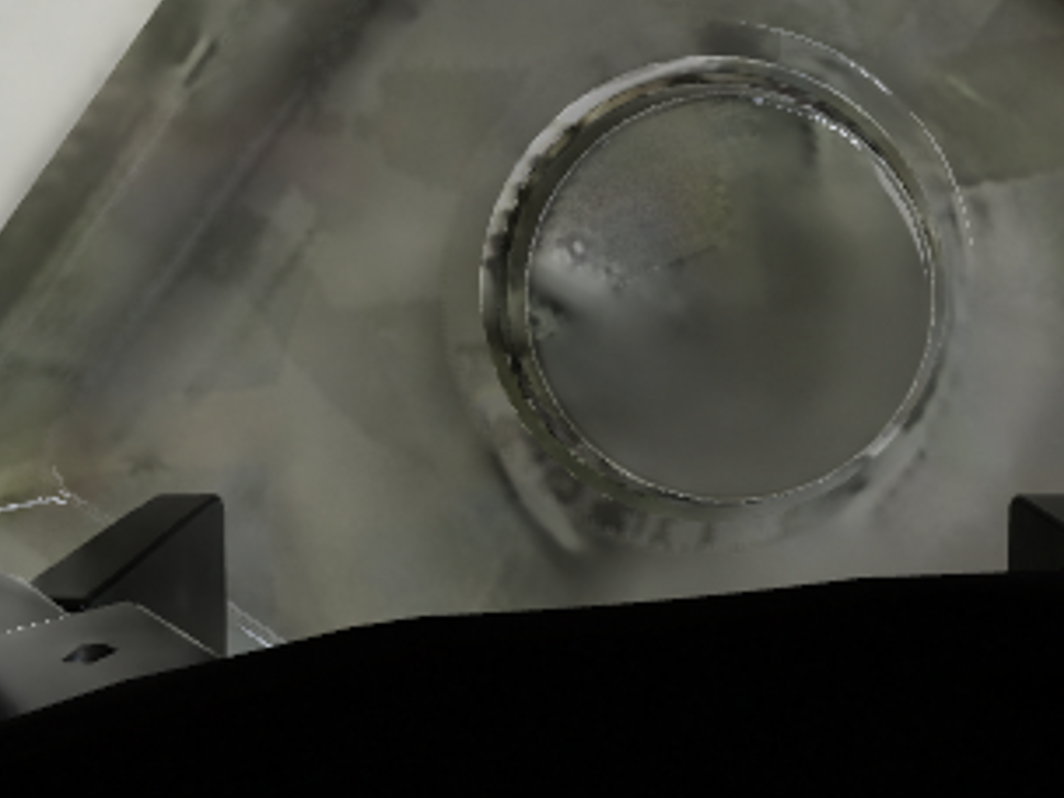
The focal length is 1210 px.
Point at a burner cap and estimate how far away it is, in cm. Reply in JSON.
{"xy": [670, 239], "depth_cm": 18.7}
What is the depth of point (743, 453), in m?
0.189
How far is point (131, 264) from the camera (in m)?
0.212
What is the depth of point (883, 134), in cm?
21.3
